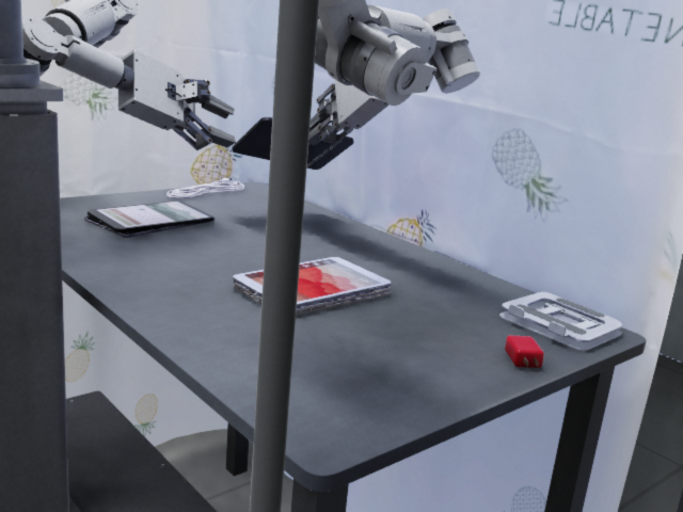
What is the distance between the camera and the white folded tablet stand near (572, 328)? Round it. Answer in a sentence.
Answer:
Its depth is about 101 centimeters.
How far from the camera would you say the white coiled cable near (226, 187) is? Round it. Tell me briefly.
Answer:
Around 162 centimeters.
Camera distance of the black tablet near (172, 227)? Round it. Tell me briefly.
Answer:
Looks like 132 centimeters.
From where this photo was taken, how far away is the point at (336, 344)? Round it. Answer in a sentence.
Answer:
I'd say 93 centimeters.
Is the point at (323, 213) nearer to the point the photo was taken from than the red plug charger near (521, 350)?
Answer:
no
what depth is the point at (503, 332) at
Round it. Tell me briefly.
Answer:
101 centimeters, roughly.
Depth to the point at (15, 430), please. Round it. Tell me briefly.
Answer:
Somewhere near 94 centimeters.
